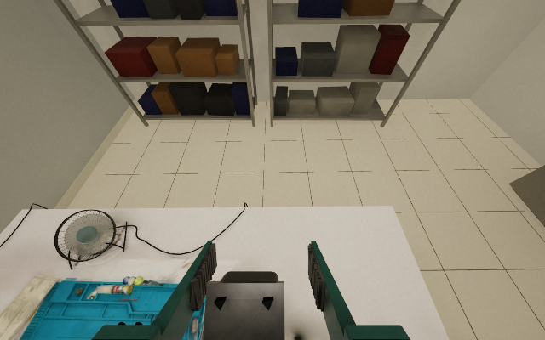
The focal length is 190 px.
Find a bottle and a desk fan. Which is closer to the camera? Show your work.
Bottle: pixel (110, 290), depth ≈ 51.9 cm
Desk fan: pixel (100, 232), depth ≈ 58.0 cm
Compare the depths: 51.9 < 58.0
Closer to the camera: bottle
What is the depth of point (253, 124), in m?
2.02
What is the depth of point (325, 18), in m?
1.30
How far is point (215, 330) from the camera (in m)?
0.06
